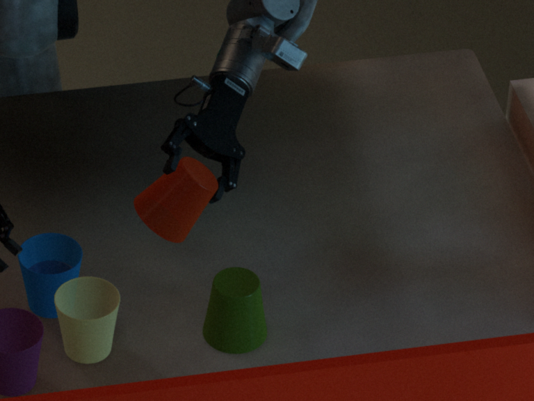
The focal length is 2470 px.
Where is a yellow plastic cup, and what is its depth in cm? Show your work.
Position in the image: (77, 306)
Edges: (87, 276), (87, 364)
Size in the image = 364 - 276 = 88 px
Physical size ≈ 10.4 cm
Depth = focal length × physical size / size in the image = 2470 × 10.4 / 88 = 291.9 cm
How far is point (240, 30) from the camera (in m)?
3.014
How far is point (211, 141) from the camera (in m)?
2.952
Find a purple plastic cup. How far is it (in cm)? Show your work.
Position in the image: (21, 340)
Edges: (4, 308), (25, 393)
Size in the image = √((25 - 4)² + (393 - 308)²) = 88 px
Physical size ≈ 10.2 cm
Depth = focal length × physical size / size in the image = 2470 × 10.2 / 88 = 286.3 cm
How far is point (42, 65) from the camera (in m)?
3.624
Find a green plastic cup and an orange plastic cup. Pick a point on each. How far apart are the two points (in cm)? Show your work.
Green plastic cup: at (232, 331), depth ≈ 293.0 cm
Orange plastic cup: at (195, 181), depth ≈ 290.7 cm
Difference across the image ≈ 18.4 cm
Depth difference = 293.0 - 290.7 = 2.3 cm
Straight-line distance = √(difference across the image² + depth difference²) = √(18.4² + 2.3²) = 18.5 cm
